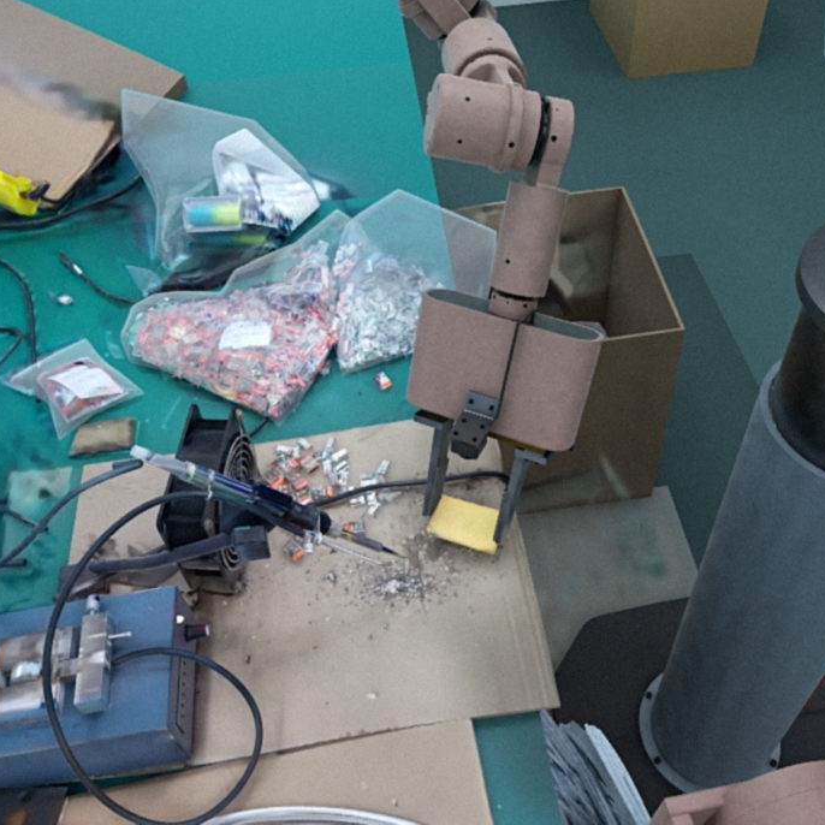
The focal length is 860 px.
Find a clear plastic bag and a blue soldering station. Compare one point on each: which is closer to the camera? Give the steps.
Clear plastic bag: pixel (213, 167), depth ≈ 109.5 cm
Blue soldering station: pixel (57, 698), depth ≈ 60.9 cm
Comparison: 60.9 < 109.5
Closer to the camera: blue soldering station
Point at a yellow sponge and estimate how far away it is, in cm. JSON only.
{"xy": [462, 523], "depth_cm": 75.3}
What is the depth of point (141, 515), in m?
0.804
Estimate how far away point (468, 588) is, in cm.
73.6
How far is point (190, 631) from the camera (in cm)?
68.0
